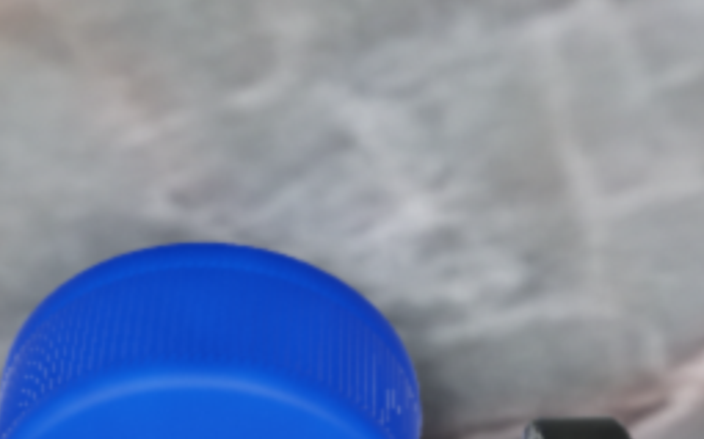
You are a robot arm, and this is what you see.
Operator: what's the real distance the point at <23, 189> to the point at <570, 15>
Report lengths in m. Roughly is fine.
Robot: 0.04
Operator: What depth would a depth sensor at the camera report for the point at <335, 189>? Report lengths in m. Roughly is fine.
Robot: 0.10
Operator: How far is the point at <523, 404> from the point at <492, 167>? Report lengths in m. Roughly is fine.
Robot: 0.02
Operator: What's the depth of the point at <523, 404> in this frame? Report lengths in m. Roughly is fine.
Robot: 0.11
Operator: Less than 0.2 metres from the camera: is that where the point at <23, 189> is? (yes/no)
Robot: yes
